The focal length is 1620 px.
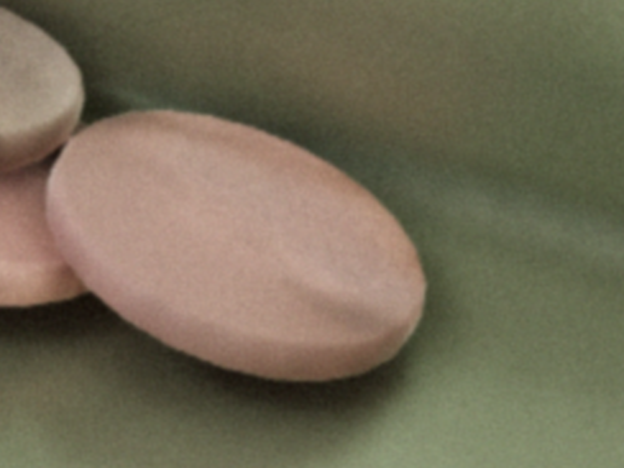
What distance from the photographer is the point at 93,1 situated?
0.965 ft

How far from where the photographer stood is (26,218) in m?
0.247

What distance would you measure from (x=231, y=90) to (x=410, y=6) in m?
0.037

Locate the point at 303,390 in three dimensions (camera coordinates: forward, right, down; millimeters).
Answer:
(248, -1, 24)

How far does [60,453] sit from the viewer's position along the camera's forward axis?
228mm

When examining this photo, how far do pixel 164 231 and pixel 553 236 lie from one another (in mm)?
79

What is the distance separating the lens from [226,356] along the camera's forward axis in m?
0.231

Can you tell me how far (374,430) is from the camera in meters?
0.243

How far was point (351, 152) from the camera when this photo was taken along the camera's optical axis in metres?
0.294

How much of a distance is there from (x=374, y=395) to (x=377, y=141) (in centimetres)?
6.0

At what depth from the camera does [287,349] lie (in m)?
0.232

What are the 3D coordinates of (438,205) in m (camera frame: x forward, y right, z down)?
(0.291, 0.022, -0.005)

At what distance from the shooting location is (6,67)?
27.3cm

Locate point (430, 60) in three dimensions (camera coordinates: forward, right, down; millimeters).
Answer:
(285, 21, -30)

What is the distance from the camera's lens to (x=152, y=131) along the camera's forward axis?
0.267 m
